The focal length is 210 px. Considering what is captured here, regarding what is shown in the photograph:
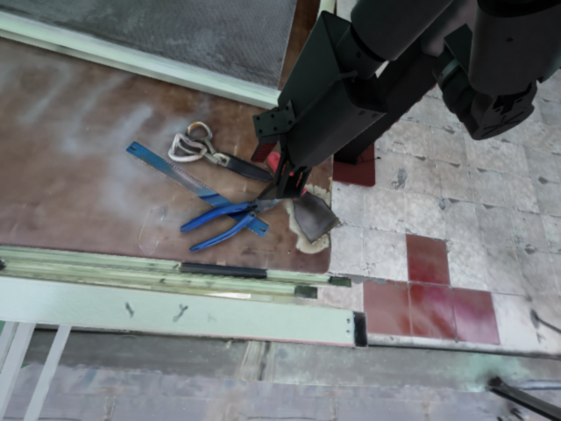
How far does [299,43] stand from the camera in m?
0.557

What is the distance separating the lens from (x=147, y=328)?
12.78 inches

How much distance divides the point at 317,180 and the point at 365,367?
46.46 inches

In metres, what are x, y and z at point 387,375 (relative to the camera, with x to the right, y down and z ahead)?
(0.578, 0.890, 1.131)

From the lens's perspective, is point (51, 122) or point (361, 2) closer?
point (361, 2)

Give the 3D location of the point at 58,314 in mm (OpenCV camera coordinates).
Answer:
(-326, 153, 308)

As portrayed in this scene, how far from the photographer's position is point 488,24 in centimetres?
17.1

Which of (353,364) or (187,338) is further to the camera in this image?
(353,364)

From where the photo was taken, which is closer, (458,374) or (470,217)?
(458,374)

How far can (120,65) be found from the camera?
1.437 ft

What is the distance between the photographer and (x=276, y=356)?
1061mm

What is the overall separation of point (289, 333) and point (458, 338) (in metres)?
1.531

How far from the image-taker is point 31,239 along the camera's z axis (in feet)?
1.133

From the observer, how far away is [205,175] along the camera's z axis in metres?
0.423

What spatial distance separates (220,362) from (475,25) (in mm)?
1306

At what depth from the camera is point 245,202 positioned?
1.339 feet

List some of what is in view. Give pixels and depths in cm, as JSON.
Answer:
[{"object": "red handled scraper", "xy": [321, 221], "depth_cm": 43.0}, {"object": "blue handled pliers", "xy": [265, 204], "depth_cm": 41.3}, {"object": "blue hacksaw blade", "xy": [205, 192], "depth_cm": 41.2}, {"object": "scissors", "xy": [250, 168], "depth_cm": 43.5}]

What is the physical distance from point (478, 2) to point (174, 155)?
1.453 ft
